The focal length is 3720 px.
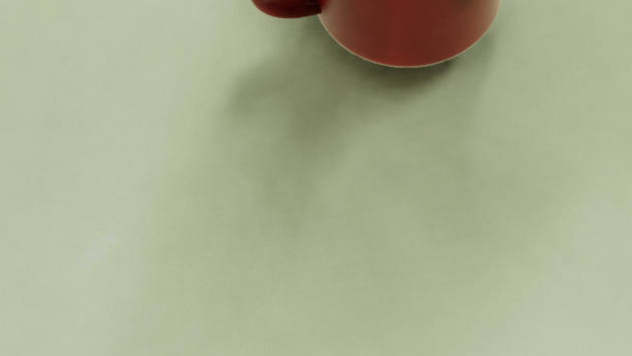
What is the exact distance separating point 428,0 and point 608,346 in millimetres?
157

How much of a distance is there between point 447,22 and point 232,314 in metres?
0.148

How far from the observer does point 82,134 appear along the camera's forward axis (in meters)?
1.563

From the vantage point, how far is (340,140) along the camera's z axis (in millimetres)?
1557

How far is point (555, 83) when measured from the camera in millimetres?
1569

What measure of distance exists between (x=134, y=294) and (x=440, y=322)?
126 mm

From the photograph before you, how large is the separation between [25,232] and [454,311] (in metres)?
0.181

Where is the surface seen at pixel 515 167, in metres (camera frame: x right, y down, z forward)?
(0.083, -0.004, 1.547)

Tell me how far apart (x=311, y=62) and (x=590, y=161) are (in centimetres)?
12.7

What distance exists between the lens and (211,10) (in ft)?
5.232

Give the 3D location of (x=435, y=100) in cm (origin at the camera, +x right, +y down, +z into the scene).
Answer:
(5.0, -3.3, 156.7)

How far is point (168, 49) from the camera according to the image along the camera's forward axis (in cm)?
158.4

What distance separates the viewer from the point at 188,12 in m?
1.594

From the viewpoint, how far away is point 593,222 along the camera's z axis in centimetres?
153.2

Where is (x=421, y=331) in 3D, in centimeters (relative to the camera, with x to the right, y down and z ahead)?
(4.3, 6.2, 150.7)

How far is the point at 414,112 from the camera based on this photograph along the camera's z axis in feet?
5.130

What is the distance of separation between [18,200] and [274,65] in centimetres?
12.5

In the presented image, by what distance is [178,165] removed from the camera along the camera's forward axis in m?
1.553
